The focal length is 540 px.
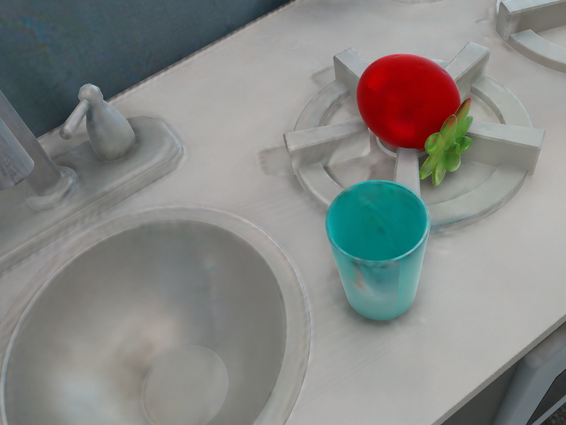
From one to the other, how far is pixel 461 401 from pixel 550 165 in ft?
0.444

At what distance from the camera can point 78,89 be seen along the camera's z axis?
1.301 feet

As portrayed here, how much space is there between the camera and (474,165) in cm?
28.9

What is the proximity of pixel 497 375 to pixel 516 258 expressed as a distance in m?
0.056

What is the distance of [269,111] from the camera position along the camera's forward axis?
34.3 cm

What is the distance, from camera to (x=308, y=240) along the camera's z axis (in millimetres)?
278

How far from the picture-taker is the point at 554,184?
273 millimetres

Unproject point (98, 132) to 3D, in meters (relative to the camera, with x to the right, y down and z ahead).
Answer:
(-0.107, -0.046, 0.312)

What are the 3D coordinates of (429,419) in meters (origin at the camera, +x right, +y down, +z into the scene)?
(0.059, 0.083, 0.216)

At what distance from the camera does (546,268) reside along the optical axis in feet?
0.810

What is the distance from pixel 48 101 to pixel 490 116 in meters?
0.299

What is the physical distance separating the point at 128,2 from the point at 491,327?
31.3cm

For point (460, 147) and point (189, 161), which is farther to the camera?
point (189, 161)

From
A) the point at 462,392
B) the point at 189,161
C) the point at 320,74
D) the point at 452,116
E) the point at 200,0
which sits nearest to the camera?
the point at 462,392

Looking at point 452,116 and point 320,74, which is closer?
point 452,116

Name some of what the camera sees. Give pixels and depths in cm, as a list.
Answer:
- tap handle (119,136): 31.8 cm
- teal cup (380,224): 24.1 cm
- red toy strawberry (424,95): 25.9 cm

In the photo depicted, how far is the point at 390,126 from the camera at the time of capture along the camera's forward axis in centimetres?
26.9

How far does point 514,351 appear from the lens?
0.227m
